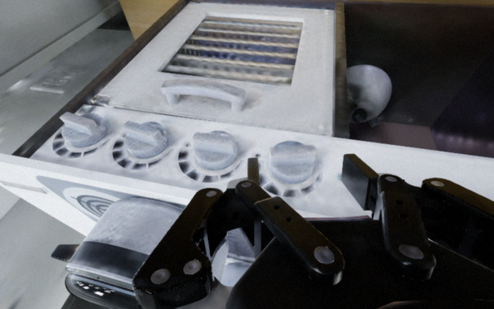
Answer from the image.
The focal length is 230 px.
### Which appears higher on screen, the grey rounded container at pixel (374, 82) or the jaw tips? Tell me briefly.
The grey rounded container at pixel (374, 82) is higher in the photo.

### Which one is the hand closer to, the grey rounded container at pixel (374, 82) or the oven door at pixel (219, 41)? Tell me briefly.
It's the oven door.

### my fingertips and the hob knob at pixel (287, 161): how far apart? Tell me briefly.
The gap is 1.1 in.

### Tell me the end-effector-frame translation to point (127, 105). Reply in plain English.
7.2 in left, 0.9 in up and 5.1 in forward to reach point (127, 105).

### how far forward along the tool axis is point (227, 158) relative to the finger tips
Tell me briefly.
Around 1.3 in forward.

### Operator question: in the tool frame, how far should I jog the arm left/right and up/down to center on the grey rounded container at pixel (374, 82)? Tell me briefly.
You'd move 8.4 in right and 1.5 in up.

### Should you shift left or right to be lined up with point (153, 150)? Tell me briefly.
Left, judging by the image.

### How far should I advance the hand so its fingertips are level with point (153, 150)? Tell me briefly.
Still 2.0 in.

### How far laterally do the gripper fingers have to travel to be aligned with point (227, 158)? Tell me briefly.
For point (227, 158): 2.1 in left.

